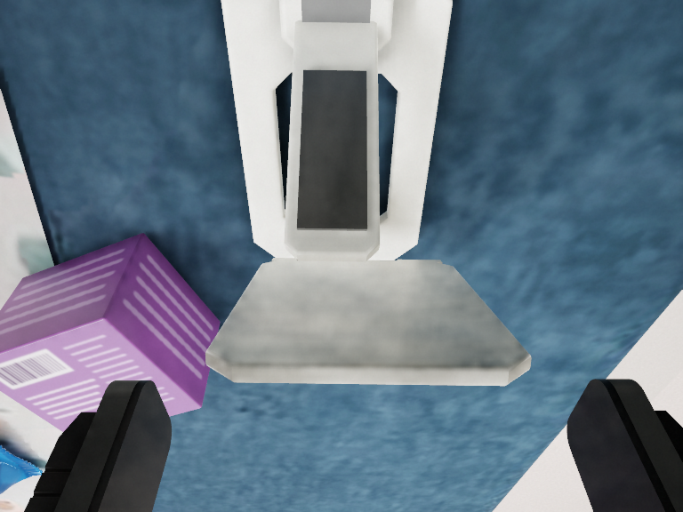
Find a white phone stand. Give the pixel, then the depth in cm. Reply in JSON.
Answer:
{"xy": [429, 318], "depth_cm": 12.2}

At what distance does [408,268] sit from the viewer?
17.0 centimetres

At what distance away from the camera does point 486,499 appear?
366 millimetres

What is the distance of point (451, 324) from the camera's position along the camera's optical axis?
11.9 cm

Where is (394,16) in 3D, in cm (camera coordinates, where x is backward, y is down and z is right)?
(-14.2, -7.0, 1.6)

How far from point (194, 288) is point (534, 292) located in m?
0.16

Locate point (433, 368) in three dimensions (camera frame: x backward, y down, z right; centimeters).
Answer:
(-9.7, 2.2, 1.8)

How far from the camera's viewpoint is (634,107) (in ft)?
0.55

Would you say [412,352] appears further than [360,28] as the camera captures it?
No

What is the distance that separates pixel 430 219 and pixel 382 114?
0.165 feet

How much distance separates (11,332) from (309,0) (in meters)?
0.16

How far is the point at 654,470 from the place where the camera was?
77 mm

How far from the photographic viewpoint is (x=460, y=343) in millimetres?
107

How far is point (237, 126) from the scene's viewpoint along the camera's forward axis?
0.566 ft

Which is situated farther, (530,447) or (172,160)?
(530,447)

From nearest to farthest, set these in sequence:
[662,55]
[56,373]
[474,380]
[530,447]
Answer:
[474,380]
[662,55]
[56,373]
[530,447]

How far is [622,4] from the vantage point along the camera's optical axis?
0.15 m

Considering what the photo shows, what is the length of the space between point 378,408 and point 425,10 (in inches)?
8.62
